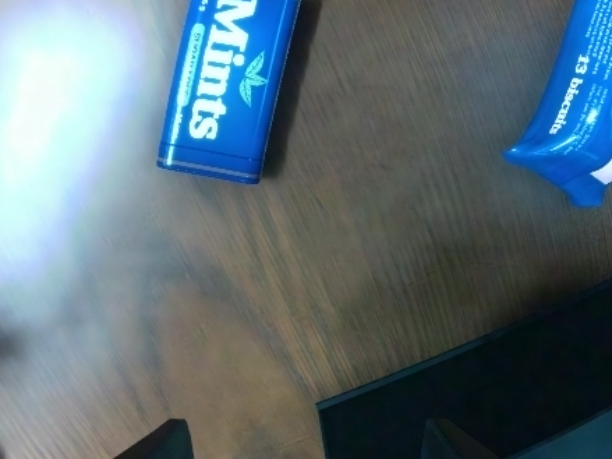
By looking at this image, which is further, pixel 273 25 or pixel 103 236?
pixel 103 236

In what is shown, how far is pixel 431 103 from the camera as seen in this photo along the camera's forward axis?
7.96 inches

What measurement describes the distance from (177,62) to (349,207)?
0.09 meters

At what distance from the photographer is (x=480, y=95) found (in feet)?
0.66

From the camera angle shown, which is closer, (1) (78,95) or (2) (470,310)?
(1) (78,95)

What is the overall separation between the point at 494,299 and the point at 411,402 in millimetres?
64

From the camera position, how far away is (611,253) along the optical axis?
222 mm

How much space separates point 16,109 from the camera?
0.629 ft

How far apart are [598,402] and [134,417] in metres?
0.21

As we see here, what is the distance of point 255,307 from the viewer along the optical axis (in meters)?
0.22

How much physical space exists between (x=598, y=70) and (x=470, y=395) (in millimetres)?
145

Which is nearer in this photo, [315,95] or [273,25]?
[273,25]

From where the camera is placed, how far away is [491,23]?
0.20 metres

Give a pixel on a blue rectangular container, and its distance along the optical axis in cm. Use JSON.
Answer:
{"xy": [244, 69], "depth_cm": 17.5}

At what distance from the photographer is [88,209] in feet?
0.67

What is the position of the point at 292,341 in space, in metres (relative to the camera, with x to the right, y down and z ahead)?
(-0.007, 0.051, 0.222)

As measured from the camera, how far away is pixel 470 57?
198mm

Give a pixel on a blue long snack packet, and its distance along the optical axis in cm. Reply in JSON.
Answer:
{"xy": [605, 105], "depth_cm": 16.2}

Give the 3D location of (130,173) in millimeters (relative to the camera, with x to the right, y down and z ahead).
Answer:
(-75, -25, 202)
